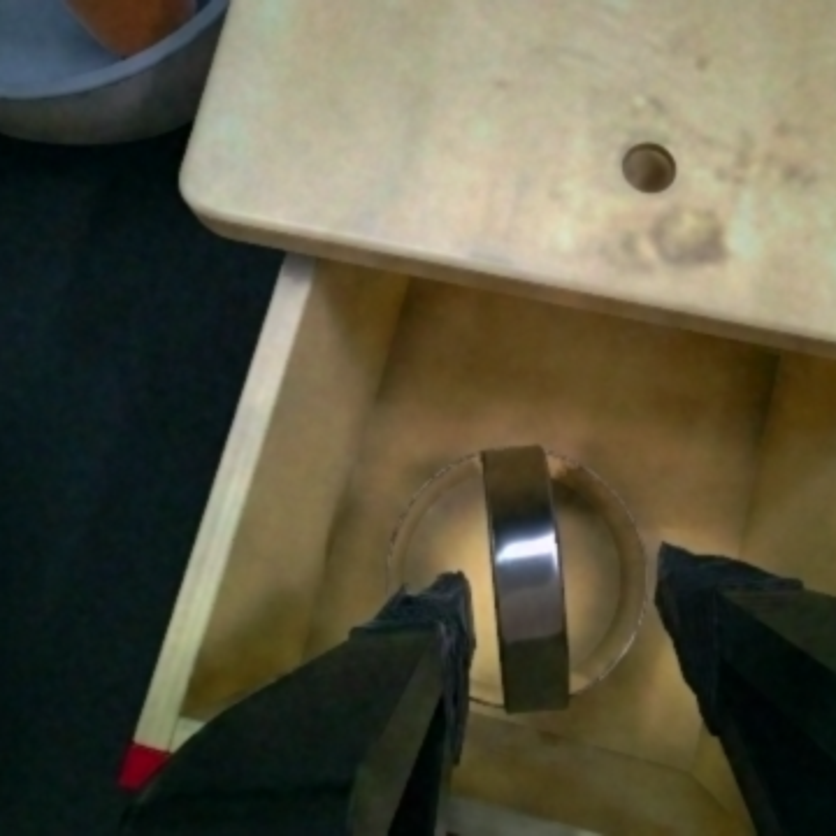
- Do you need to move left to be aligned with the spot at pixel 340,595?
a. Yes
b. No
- a
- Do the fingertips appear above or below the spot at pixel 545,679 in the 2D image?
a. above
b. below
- a
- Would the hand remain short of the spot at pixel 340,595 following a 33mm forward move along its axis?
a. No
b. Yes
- b
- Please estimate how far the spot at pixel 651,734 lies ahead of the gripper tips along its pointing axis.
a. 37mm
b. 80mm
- a
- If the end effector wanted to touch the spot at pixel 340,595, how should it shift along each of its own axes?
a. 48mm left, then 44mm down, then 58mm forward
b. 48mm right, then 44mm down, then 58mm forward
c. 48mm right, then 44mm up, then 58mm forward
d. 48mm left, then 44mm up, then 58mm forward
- a
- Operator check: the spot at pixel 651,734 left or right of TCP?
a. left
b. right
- b
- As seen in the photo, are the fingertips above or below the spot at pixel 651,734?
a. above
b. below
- a
